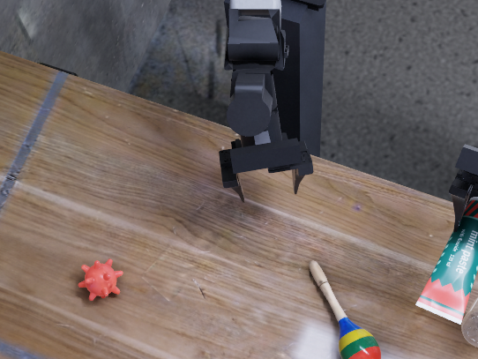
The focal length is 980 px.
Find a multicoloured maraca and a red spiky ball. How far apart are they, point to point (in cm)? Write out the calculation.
Multicoloured maraca: at (364, 345), depth ≈ 140.9 cm
Red spiky ball: at (99, 286), depth ≈ 150.9 cm
Difference in the image plane ≈ 39.6 cm
Depth difference = 150.9 - 140.9 = 10.0 cm
Distance = √(difference in the image plane² + depth difference²) = √(39.6² + 10.0²) = 40.8 cm
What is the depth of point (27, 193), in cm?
163.9
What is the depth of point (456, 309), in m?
1.232
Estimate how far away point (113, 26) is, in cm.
243.4
